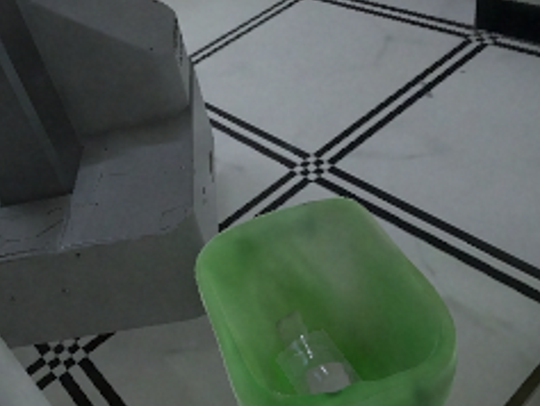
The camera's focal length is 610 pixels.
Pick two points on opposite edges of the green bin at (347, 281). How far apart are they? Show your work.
Actual span: about 24.1 cm
Edge pixels: (230, 385), (440, 296)
Span in pixels = sqrt((440 - 230)^2 + (385 - 296)^2) = 228 px
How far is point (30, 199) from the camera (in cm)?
94.2
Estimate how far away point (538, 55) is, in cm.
135.0
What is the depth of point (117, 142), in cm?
100.9
